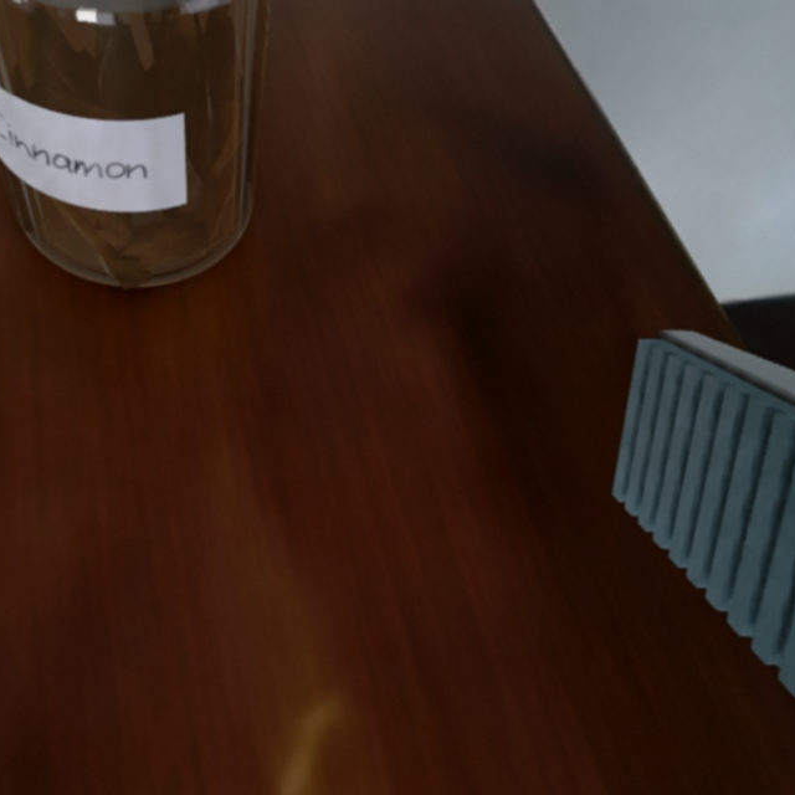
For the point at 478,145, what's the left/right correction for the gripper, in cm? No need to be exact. Right: 6 centimetres
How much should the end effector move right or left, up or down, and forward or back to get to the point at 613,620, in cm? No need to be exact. Right: 8 centimetres, down: 8 centimetres, forward: 6 centimetres
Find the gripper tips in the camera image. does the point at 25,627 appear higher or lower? Lower
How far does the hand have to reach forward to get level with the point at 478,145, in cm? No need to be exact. 19 centimetres
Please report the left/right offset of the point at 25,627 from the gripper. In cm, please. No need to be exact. Left: 7 centimetres
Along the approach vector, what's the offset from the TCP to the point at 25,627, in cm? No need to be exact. 4 centimetres
